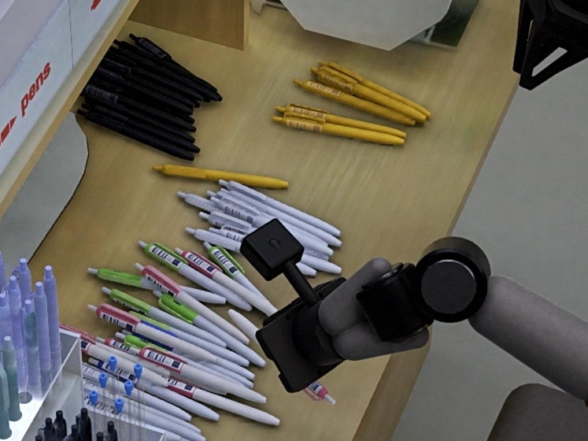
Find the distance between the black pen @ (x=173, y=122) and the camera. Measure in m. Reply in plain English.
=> The range from the camera to the black pen @ (x=173, y=122) is 2.39 metres.
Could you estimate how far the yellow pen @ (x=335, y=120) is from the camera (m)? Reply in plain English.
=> The yellow pen @ (x=335, y=120) is at a depth of 2.41 metres.
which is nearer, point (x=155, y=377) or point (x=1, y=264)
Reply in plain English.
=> Of point (x=155, y=377) and point (x=1, y=264), the lower depth value goes to point (x=1, y=264).
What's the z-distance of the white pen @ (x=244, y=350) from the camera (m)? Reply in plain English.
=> The white pen @ (x=244, y=350) sits 2.18 metres from the camera.
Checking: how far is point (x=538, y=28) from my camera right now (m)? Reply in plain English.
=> In camera coordinates, point (x=538, y=28) has a depth of 2.22 metres.
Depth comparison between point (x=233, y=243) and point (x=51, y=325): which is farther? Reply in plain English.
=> Between point (x=51, y=325) and point (x=233, y=243), the one that lies farther from the camera is point (x=233, y=243).
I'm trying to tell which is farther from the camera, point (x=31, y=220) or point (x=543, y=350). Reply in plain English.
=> Between point (x=31, y=220) and point (x=543, y=350), the object deeper in the scene is point (x=31, y=220).
